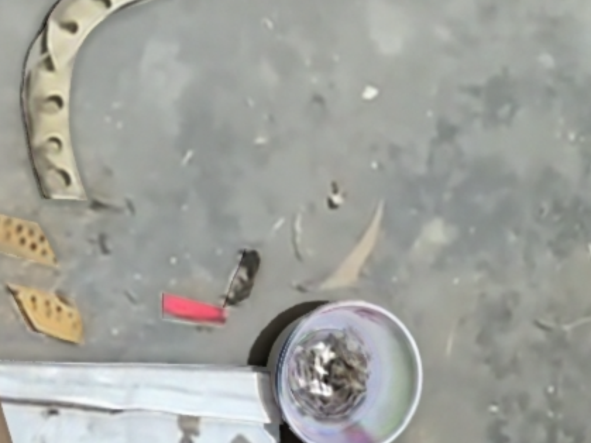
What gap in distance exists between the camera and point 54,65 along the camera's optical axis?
909 mm

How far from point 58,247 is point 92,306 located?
0.040 meters

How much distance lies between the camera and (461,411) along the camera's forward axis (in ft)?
3.364

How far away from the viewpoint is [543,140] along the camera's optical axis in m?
1.052

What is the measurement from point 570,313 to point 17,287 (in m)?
0.369

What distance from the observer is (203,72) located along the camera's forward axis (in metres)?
0.953

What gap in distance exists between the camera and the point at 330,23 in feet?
3.244

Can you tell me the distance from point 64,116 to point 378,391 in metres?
0.259

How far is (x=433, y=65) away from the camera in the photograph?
1.019m

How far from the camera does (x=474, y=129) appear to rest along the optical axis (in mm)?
1031

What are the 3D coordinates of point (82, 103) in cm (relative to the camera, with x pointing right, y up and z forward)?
(-12.3, 6.8, 92.1)

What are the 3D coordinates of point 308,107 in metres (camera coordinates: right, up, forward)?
(0.008, 0.069, 0.982)

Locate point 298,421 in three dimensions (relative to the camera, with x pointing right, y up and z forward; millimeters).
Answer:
(1, -120, 975)

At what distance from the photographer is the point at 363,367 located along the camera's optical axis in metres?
0.983

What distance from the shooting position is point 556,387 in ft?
3.460
